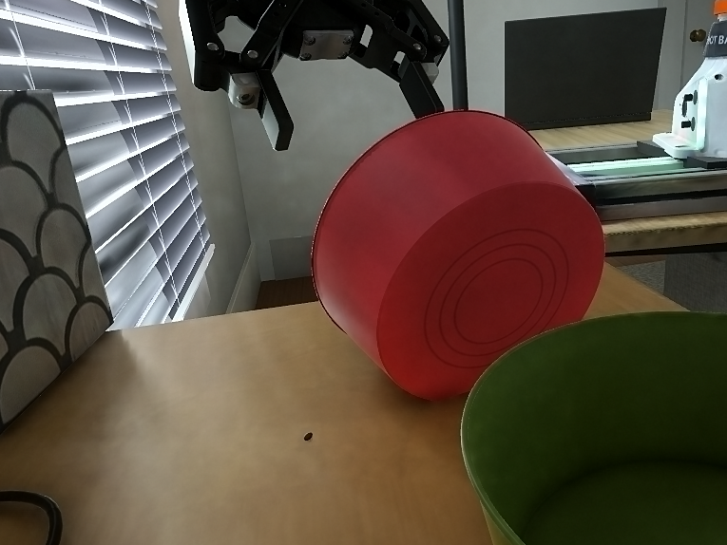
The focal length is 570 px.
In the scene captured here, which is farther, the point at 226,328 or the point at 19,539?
the point at 226,328

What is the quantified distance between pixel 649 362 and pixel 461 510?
0.074m

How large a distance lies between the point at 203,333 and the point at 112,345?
0.154 ft

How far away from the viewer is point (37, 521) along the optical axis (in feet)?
0.631

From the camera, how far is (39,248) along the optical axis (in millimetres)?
283

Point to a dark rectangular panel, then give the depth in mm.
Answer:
(545,92), 1305 mm

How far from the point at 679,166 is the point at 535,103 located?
0.775 meters

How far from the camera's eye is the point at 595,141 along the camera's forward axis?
1081 mm

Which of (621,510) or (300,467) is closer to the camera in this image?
(621,510)

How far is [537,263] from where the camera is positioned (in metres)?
0.205

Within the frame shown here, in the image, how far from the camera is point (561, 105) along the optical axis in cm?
132.0

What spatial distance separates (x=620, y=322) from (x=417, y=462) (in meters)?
0.082

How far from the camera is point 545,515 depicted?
160 millimetres

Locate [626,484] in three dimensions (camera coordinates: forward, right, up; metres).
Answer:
(0.166, 0.080, -0.065)

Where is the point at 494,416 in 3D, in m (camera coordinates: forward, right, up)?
(0.149, 0.035, -0.038)

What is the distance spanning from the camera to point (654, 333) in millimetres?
169

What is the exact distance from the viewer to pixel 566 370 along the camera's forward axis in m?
0.168

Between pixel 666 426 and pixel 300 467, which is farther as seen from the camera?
pixel 300 467
